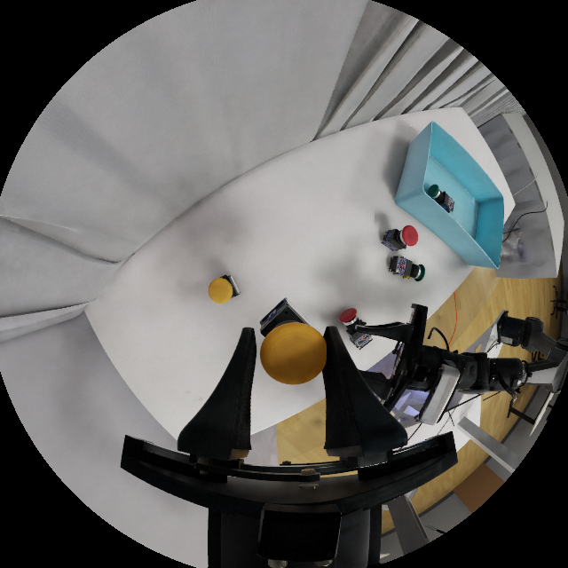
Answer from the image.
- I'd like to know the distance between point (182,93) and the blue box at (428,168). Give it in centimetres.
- 54.9 cm
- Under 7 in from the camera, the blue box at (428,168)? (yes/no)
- No
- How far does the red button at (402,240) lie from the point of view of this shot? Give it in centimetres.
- 31.8 cm
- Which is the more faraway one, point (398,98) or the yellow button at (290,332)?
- Point (398,98)
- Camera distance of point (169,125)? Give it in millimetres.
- 136 mm
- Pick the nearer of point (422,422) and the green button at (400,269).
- Point (422,422)
